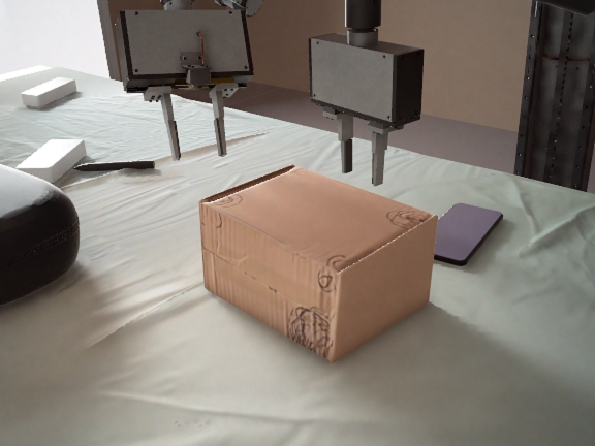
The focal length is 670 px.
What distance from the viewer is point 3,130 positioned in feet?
4.38

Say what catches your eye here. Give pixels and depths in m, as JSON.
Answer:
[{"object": "white rectangular block", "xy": [53, 155], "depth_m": 1.102}, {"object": "brown cardboard box", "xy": [330, 254], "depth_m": 0.605}, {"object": "purple phone", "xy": [468, 230], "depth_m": 0.835}, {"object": "black marker pen", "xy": [92, 166], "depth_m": 1.090}]

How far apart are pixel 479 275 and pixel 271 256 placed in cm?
25.8

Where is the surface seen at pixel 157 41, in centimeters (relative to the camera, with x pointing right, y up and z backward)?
(-16.3, 21.1, -77.2)

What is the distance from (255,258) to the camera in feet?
2.17

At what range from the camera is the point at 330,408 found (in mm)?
572

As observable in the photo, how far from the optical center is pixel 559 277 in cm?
74.6

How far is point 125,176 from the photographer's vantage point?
1076 millimetres

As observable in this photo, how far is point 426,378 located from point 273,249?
0.18 metres

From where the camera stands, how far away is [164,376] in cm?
61.9

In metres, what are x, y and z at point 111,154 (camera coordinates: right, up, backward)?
(-0.331, 0.122, -1.175)

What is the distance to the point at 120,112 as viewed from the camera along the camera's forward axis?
1.41 m

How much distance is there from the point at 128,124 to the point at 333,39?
632 mm

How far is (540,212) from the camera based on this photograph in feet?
2.93

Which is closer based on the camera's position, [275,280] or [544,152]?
[275,280]

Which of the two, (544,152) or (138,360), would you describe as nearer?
(138,360)

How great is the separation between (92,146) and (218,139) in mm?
504

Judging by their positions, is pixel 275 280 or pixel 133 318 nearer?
pixel 275 280
